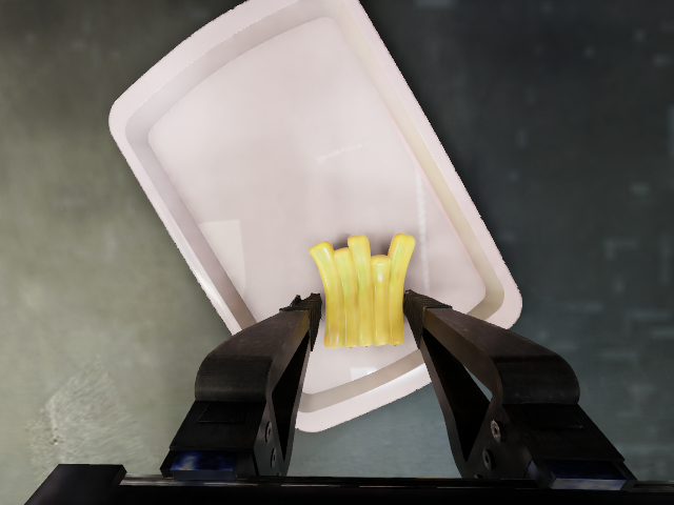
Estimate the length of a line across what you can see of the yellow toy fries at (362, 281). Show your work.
Actual size ≈ 5.7 cm
Edge pixels: (361, 234), (364, 345)
Apparent size = √((364 - 361)² + (345 - 234)²) = 111 px
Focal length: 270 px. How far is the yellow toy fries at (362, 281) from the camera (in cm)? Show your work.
Depth = focal length × actual size / apparent size = 270 × 5.7 / 111 = 13.9 cm
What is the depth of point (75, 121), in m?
0.156
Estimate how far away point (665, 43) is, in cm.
14.4
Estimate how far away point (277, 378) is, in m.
0.080
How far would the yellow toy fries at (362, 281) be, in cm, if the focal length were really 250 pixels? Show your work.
Depth = focal length × actual size / apparent size = 250 × 5.7 / 111 = 12.8 cm
